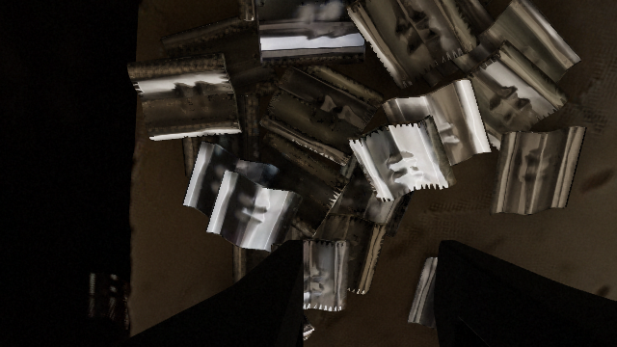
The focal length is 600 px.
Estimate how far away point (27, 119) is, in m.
0.145
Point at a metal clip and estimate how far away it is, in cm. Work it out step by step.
Location: (322, 129)
Endpoints: (276, 87), (363, 131)
Span in the image = √((363 − 276)² + (131 − 87)²) = 97 px
Actual span ≈ 1.8 cm
Depth = focal length × actual span ÷ span in the image = 600 × 1.8 ÷ 97 = 11.1 cm
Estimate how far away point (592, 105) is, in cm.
10.5
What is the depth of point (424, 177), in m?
0.109
